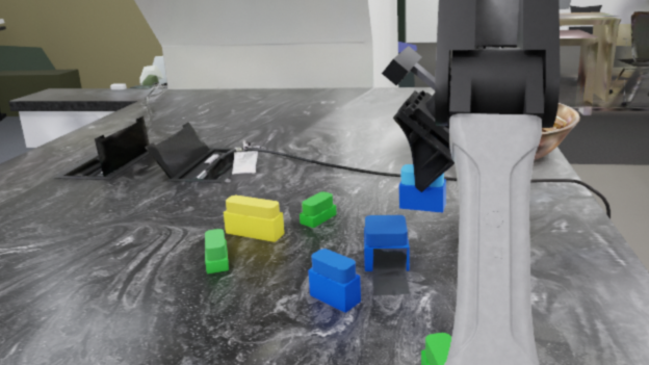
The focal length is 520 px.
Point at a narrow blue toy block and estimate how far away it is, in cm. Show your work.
Location: (328, 276)
Endpoints: (309, 270), (360, 290)
Apparent span = √((360 - 309)² + (290 - 270)²) = 55 px
Real span ≈ 7.2 cm
Distance = focal length · real span / apparent span = 520 · 7.2 / 55 = 68.1 cm
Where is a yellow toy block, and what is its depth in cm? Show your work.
Location: (253, 211)
Endpoints: (223, 213), (283, 222)
Apparent span = √((283 - 223)² + (222 - 213)²) = 61 px
Real span ≈ 10.1 cm
Distance = focal length · real span / apparent span = 520 · 10.1 / 61 = 86.1 cm
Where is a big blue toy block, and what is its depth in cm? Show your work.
Location: (381, 236)
Endpoints: (386, 215), (386, 270)
Apparent span = 270 - 215 = 55 px
Real span ≈ 8.0 cm
Distance = focal length · real span / apparent span = 520 · 8.0 / 55 = 75.6 cm
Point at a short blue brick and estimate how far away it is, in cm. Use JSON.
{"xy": [424, 201], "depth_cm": 74.3}
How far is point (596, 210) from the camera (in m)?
0.902
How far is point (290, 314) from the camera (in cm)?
65.6
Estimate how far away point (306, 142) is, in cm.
133.0
